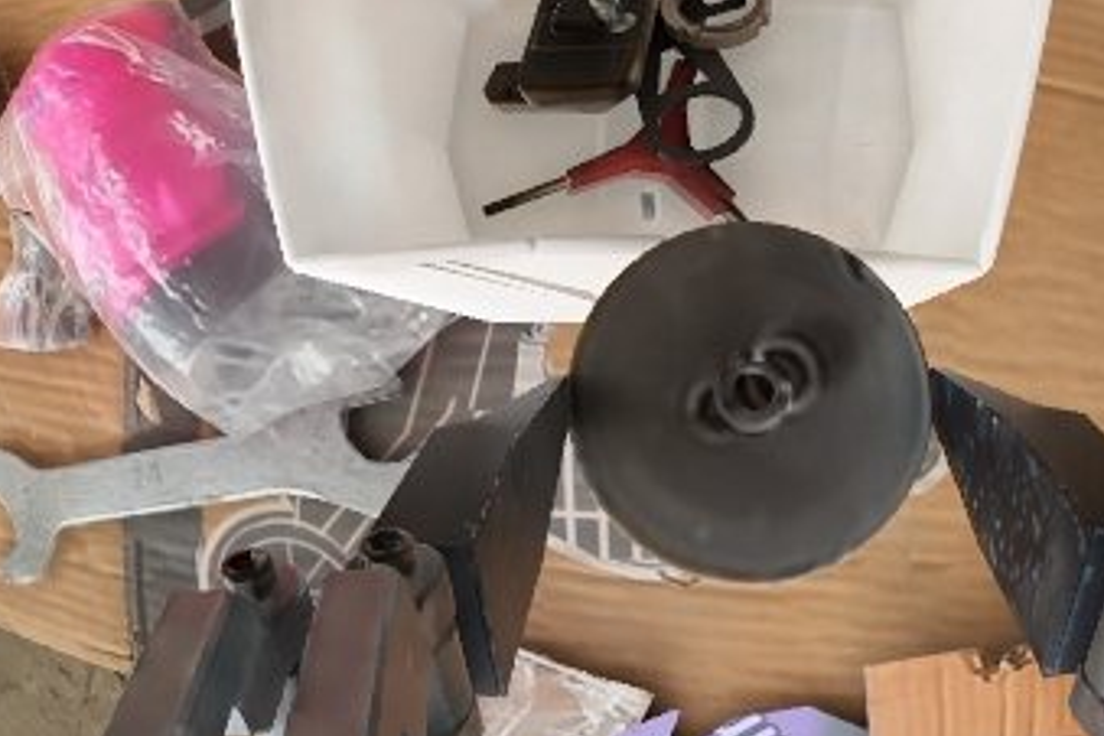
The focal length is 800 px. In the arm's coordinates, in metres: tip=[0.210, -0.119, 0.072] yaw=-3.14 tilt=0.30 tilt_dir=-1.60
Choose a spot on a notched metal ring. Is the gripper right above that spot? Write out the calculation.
Notched metal ring: pixel (734, 30)
Spot straight below the gripper: (716, 334)
Offset right in the picture: about 0.007 m
Offset up in the picture: about 0.102 m
Picture right, in the arm's axes = (cos(yaw), sin(yaw)) = (cos(-3.14), sin(-3.14)) = (-1.000, -0.002)
Picture up, in the arm's axes = (-sin(yaw), cos(yaw)) = (0.002, -1.000)
Move = offset right * picture right + offset up * picture up = 0.007 * (-1.000, -0.002) + 0.102 * (0.002, -1.000) = (-0.007, -0.102) m
New position = tip + move = (0.210, -0.119) + (-0.007, -0.102) = (0.203, -0.221) m
Length of the move = sqrt((-0.007)^2 + (-0.102)^2) = 0.102 m
Lined up (within 0.02 m)? 0.102 >= 0.02, so no
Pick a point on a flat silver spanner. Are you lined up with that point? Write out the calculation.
Flat silver spanner: pixel (324, 457)
Spot straight below the gripper: (716, 334)
Offset right in the picture: about -0.154 m
Offset up in the picture: about -0.045 m
Picture right, in the arm's axes = (cos(yaw), sin(yaw)) = (cos(-3.14), sin(-3.14)) = (-1.000, -0.002)
Picture up, in the arm's axes = (-sin(yaw), cos(yaw)) = (0.002, -1.000)
Move = offset right * picture right + offset up * picture up = -0.154 * (-1.000, -0.002) + (-0.045) * (0.002, -1.000) = (0.154, 0.045) m
New position = tip + move = (0.210, -0.119) + (0.154, 0.045) = (0.364, -0.074) m
Length of the move = sqrt(0.154^2 + 0.045^2) = 0.160 m
Lined up (within 0.02 m)? 0.160 >= 0.02, so no
